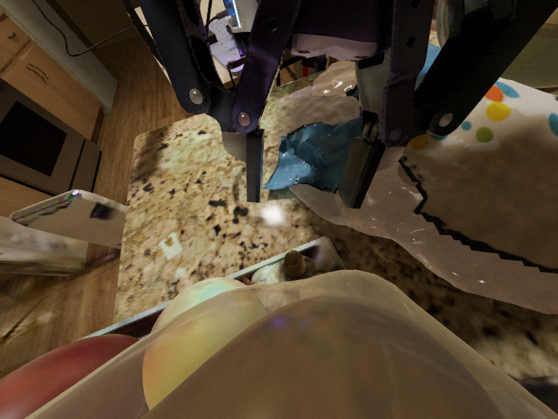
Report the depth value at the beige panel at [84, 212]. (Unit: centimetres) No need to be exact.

85 cm.

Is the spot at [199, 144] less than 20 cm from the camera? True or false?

False.

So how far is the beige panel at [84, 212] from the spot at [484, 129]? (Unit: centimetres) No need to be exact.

136 cm.

